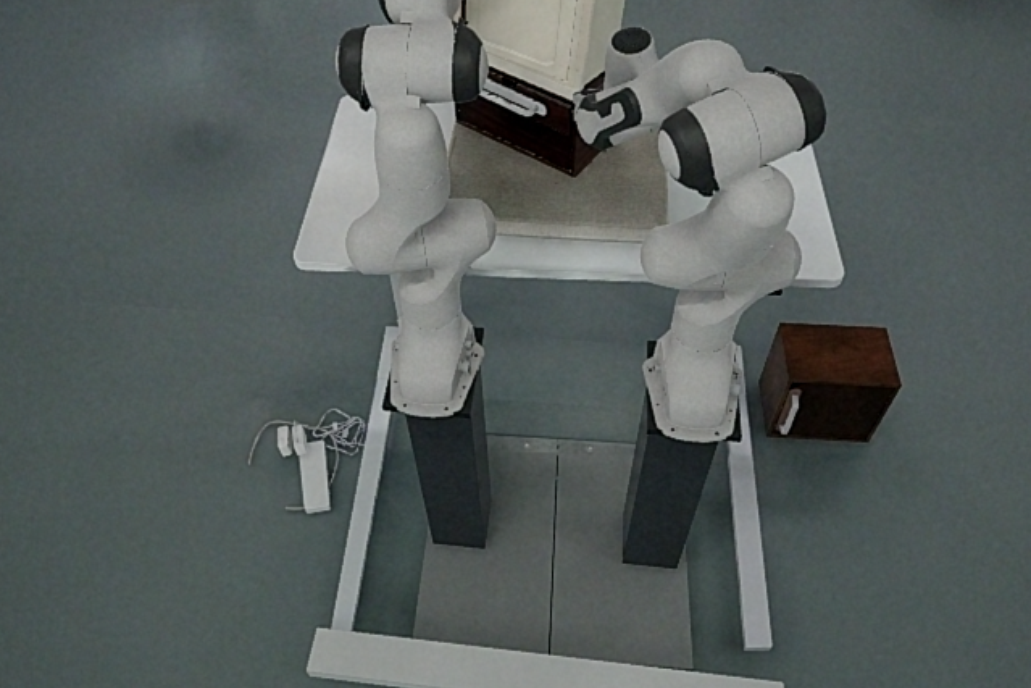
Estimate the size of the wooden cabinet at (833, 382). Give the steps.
Actual span ≈ 41.3 cm
Edges: (759, 379), (901, 386)
Apparent span = sqrt((901 - 759)^2 + (386 - 379)^2) = 142 px
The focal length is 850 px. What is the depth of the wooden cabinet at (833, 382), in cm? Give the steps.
Distance from the camera = focal length * actual span / apparent span = 850 * 41.3 / 142 = 247.2 cm
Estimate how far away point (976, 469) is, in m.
2.41
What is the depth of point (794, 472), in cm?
242.3
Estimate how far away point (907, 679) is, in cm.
205.8
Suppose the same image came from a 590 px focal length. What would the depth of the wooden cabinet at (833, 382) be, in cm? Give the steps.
Distance from the camera = focal length * actual span / apparent span = 590 * 41.3 / 142 = 171.6 cm
